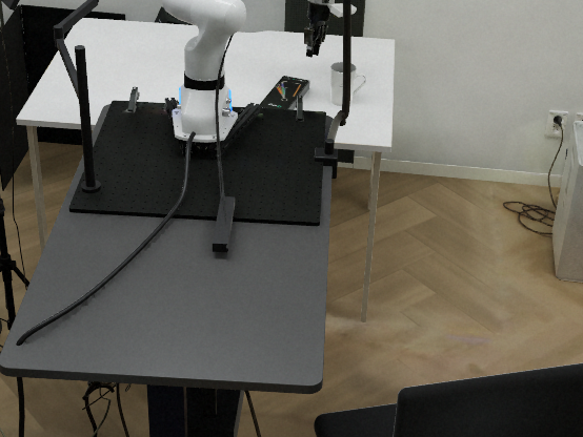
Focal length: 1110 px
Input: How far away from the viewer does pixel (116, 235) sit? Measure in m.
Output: The camera is 2.78m from pixel (116, 235).
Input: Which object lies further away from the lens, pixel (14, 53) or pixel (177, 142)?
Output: It's pixel (14, 53).
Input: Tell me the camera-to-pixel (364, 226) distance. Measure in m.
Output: Its depth is about 4.40m.
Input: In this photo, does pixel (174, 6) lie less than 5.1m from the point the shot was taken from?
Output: yes
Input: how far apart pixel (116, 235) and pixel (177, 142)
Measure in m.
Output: Just about 0.47m.
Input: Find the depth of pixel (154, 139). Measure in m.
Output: Estimated at 3.16m.
